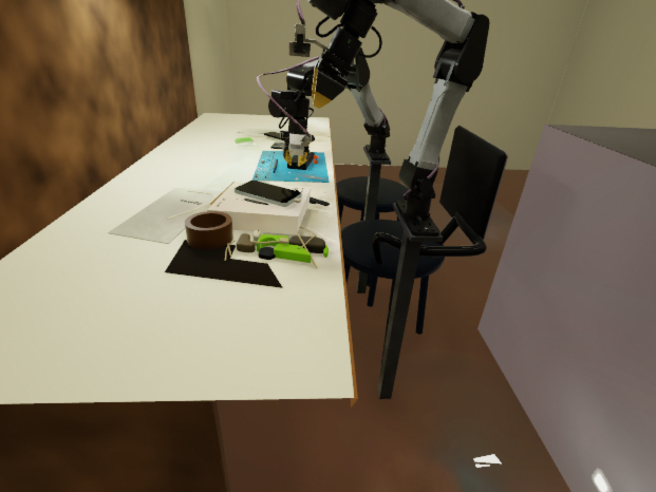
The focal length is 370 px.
For my depth test, please say which of the brown tape roll @ x=200, y=238 and the blue repair mat @ x=313, y=170 is the farther object.
Answer: The blue repair mat
Could you estimate how far the flat black sheet @ x=199, y=265 is from the camera in cm?
Answer: 74.1 cm
Need depth of point x=474, y=155 from the camera. Use cm.
Answer: 121.0 cm
Depth reading at point x=382, y=142 in cm?
Answer: 147.6 cm
Work out how far point x=467, y=138 is from the camera's viewpoint. Use cm.
Answer: 126.6 cm
What's the depth to point x=474, y=61 in cm?
Answer: 77.4 cm
distance camera point x=343, y=51
Use cm.
Answer: 71.4 cm
From where this photo was taken, how far away is point x=441, y=5 in cm?
Answer: 72.2 cm
